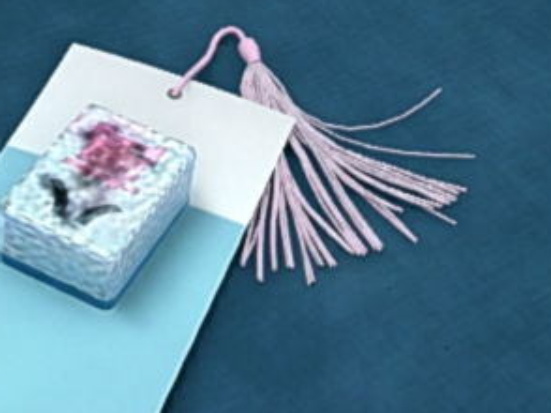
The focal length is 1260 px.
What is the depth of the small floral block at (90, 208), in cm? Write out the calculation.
Real size: about 4.7 cm
Endpoints: (39, 279), (150, 127)
Size in pixels = sqrt((150 - 39)^2 + (279 - 127)^2) = 188 px
Depth = focal length * real size / size in pixels = 1260 * 4.7 / 188 = 31.5 cm
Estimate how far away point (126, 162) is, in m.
0.312
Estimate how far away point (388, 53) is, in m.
0.391
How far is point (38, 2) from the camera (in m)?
0.386
